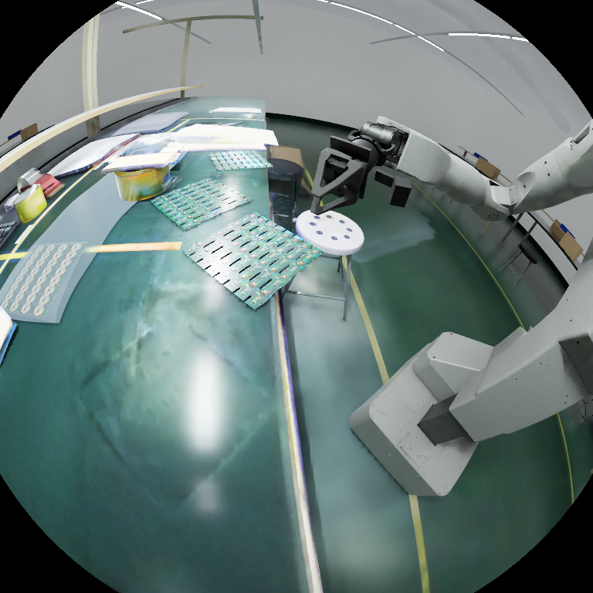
Between the green circuit board panel located at (255, 285) and the white stool located at (347, 243), which is further from where the shot was taken? Reply in plain English.
Answer:
My answer is the white stool.
Out of the phone located at (166, 158) and the spot at (408, 255), which one is the farther away? Reply in plain English.
Answer:
The spot at (408, 255) is further.
What's the camera's distance to the spot at (316, 282) in mm? Reply in plain English.
Answer:
Maybe 1379 millimeters.
Need depth of the translucent plastic strip located at (98, 213) from the camera. (Unit: mm) Reply in plain English.
Answer:
304 millimeters.
Would you say the spot at (530, 380) or the spot at (392, 344) is farther from the camera? Reply in plain English.
Answer:
the spot at (392, 344)
Say whether the spot at (398, 523) sits closer to the lens than the spot at (279, 511) does. (yes/no)
Answer:
No
